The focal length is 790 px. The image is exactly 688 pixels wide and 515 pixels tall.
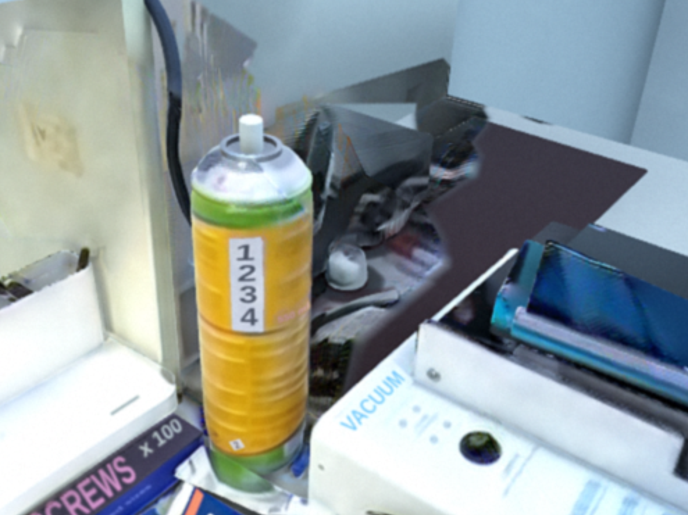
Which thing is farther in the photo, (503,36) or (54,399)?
(503,36)

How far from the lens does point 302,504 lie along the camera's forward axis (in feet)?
1.511

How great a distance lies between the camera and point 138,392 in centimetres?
48.7

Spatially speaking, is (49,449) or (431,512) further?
(49,449)

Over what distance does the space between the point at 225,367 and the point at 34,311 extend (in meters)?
0.117

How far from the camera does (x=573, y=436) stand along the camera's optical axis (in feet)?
1.384

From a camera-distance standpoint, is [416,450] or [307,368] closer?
[416,450]

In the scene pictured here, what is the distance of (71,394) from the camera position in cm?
48.2

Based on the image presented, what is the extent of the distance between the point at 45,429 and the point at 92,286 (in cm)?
8.9

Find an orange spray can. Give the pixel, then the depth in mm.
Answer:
(253, 310), 427 mm

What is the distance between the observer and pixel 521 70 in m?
1.321

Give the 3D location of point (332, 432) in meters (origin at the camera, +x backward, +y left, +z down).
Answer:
(-0.440, 0.006, 0.097)

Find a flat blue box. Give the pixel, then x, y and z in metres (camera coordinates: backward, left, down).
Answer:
[97,512], at (-0.444, 0.135, 0.141)

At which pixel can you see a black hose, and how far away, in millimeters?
(161, 21), 411 millimeters

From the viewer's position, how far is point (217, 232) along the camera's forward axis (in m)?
0.406

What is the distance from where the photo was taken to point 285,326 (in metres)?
0.441

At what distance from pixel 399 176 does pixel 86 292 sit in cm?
34.7

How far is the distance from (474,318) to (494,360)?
3.8 cm

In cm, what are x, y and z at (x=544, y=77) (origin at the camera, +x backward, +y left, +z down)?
(-142.0, -36.1, -32.6)

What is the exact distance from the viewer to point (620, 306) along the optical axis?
42.0 cm
